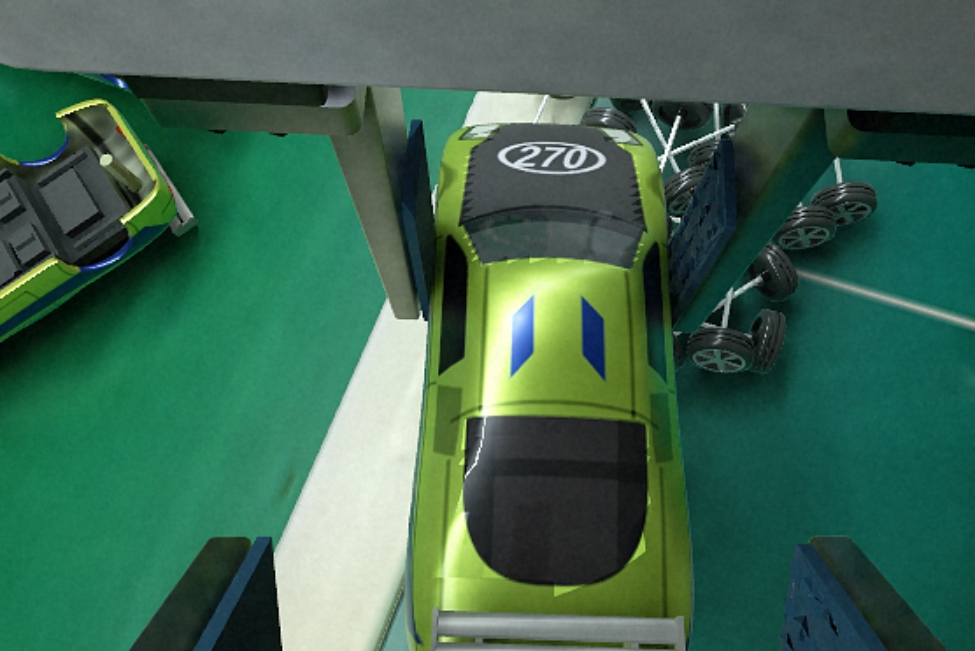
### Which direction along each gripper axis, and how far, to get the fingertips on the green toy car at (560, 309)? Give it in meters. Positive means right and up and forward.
0.007, 0.029, 0.051

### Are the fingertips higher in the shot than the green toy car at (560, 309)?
no

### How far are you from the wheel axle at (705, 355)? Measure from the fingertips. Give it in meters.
0.155

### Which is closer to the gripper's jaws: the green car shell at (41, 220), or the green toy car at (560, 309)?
green toy car

